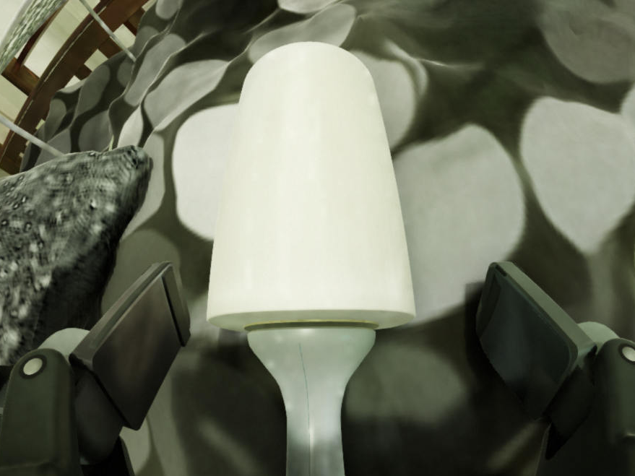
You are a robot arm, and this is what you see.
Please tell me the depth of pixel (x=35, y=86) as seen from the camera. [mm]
393
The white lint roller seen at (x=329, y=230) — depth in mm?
66
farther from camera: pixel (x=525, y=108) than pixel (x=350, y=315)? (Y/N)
Y
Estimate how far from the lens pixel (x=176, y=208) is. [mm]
155
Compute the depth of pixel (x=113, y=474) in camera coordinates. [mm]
32
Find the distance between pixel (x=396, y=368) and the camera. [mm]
93
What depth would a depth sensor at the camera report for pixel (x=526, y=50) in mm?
112
